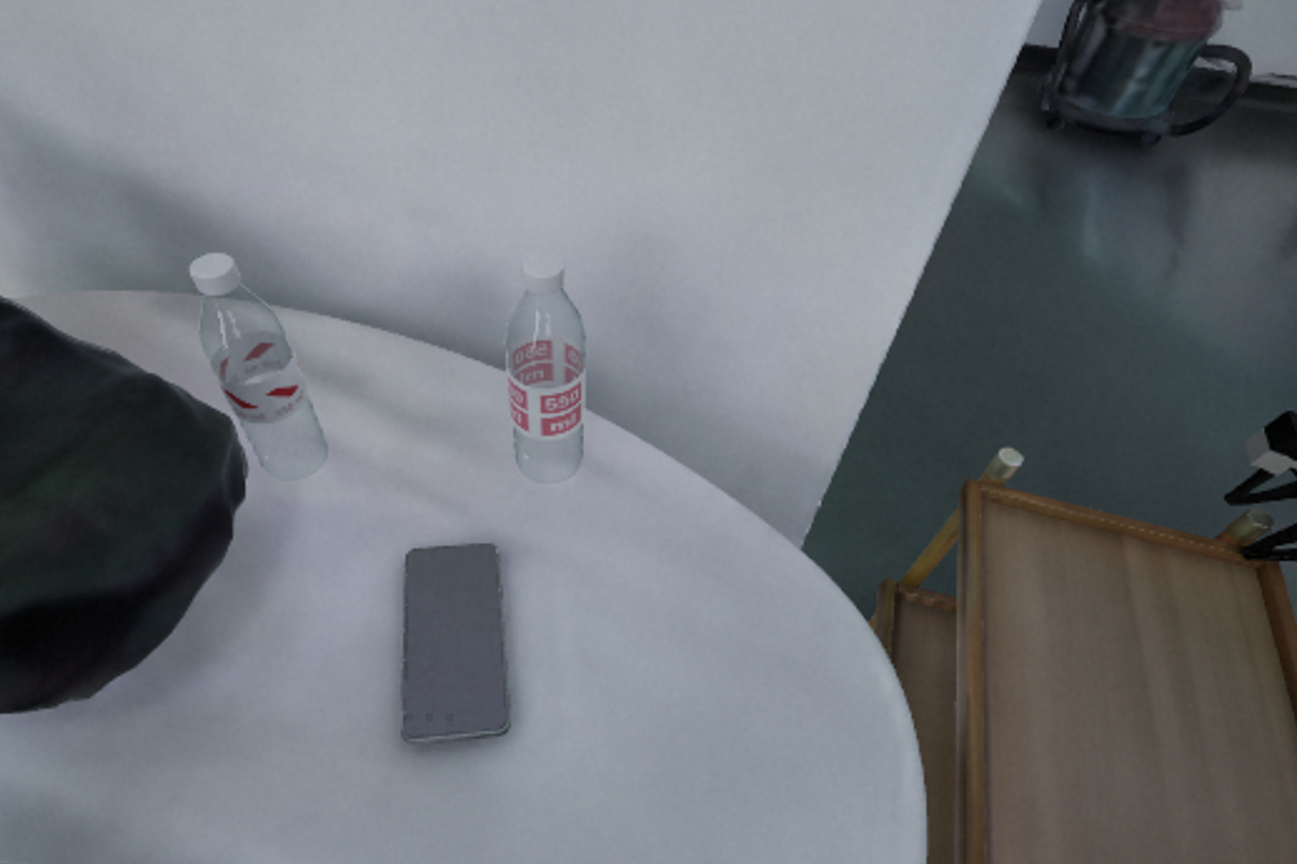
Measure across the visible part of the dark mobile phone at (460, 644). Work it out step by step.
Actual size ≈ 7.5 cm
Endpoints: (403, 644), (505, 644)
Apparent size = 505 - 403 = 102 px
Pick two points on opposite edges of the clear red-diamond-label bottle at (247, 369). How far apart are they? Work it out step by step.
Actual size ≈ 5.9 cm
Endpoints: (220, 383), (292, 347)
Apparent size = √((292 - 220)² + (383 - 347)²) = 80 px
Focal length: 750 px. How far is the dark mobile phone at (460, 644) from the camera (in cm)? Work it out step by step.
Depth = focal length × actual size / apparent size = 750 × 7.5 / 102 = 55.1 cm
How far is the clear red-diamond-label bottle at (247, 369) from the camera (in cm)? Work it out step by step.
Depth = focal length × actual size / apparent size = 750 × 5.9 / 80 = 55.3 cm
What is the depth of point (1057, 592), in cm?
71.5
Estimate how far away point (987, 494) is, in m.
0.768
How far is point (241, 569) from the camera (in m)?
0.612
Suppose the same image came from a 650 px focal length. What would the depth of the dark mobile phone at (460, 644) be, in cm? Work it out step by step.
Depth = focal length × actual size / apparent size = 650 × 7.5 / 102 = 47.8 cm
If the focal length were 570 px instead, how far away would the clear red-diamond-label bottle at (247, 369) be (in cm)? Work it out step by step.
Depth = focal length × actual size / apparent size = 570 × 5.9 / 80 = 42.0 cm
